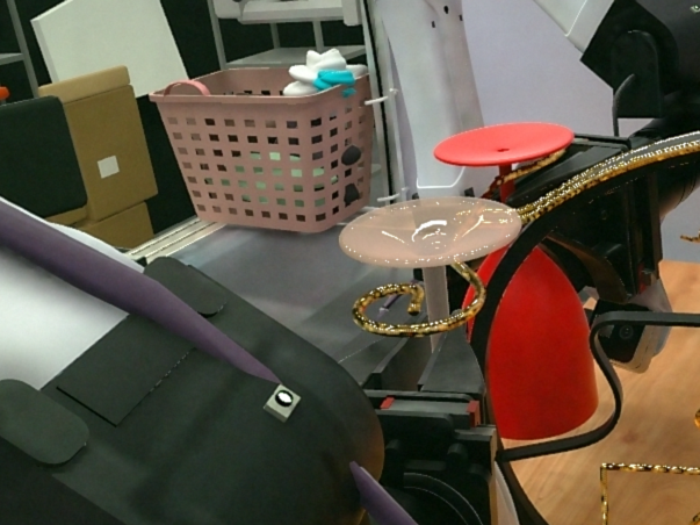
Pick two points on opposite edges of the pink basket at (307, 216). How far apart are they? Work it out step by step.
True size ≈ 29.4 cm
Edges: (173, 149), (372, 149)
Size in the image = 372 − 173 = 199 px
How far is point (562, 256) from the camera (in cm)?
53.5
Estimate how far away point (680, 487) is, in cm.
59.4
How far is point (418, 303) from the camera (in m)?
0.31
